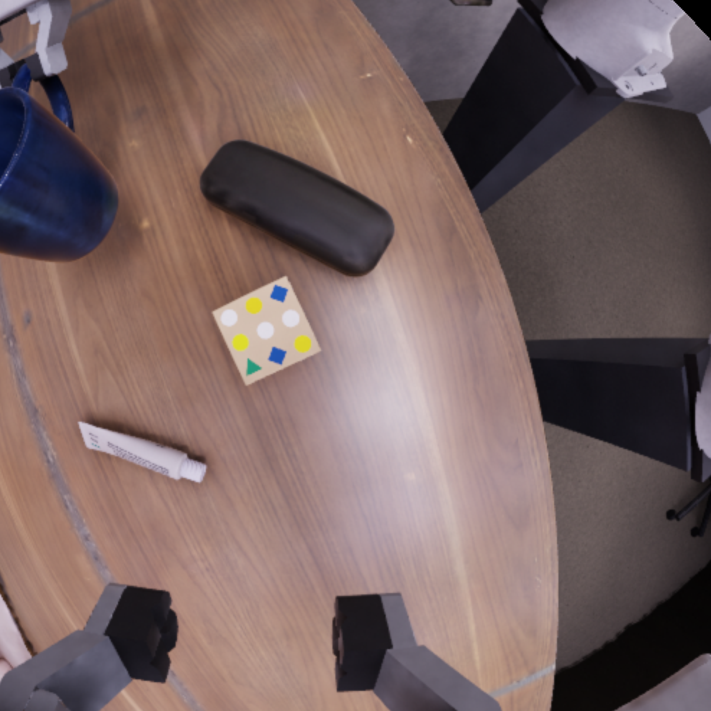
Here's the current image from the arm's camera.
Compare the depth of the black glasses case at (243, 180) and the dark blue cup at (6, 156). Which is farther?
The black glasses case
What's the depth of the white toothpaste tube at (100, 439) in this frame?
Approximately 271 mm
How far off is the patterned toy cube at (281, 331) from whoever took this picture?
Approximately 250 mm
